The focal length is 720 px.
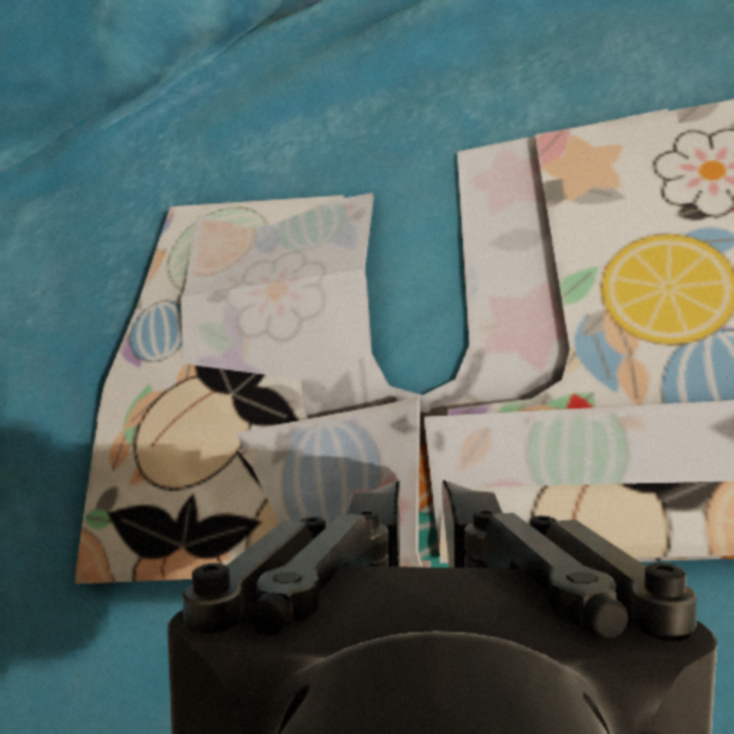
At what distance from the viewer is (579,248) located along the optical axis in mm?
297

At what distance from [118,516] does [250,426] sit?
0.069 metres

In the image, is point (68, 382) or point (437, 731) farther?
point (68, 382)

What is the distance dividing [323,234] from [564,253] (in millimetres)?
111

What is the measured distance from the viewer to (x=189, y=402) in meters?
0.320

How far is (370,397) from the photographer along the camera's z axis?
0.301 metres

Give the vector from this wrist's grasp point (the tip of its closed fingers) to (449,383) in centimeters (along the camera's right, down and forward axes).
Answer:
(1.6, -3.4, 5.6)

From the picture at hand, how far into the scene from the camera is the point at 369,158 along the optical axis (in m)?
0.361

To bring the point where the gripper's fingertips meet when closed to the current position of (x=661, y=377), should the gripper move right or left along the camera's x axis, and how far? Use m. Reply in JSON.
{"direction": "right", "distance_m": 0.091}

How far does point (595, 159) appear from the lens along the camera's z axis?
314 mm

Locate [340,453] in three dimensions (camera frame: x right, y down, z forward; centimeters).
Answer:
(-1.1, 3.4, 28.5)

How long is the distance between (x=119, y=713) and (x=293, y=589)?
8.16 inches

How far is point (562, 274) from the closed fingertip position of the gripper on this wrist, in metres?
0.115

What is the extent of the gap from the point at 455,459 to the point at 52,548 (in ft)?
0.620

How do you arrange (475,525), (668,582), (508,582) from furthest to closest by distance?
(475,525) > (508,582) > (668,582)

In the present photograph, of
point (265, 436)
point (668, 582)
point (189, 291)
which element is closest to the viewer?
point (668, 582)

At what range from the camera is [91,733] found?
284mm

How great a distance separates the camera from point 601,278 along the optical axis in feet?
0.949

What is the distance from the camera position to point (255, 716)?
107 mm

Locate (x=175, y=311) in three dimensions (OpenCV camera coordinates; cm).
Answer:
(-9.3, -2.7, 34.7)

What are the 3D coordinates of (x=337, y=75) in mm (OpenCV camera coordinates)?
(-16, -155, 381)

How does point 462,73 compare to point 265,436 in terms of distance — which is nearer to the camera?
point 265,436

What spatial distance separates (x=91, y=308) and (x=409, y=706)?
0.339m

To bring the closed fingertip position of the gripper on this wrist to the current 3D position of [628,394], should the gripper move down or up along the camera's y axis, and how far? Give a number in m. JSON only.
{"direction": "up", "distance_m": 0.030}

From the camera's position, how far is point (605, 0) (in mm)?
346

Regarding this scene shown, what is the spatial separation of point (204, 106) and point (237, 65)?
0.097 feet

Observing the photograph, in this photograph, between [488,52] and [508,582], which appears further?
[488,52]
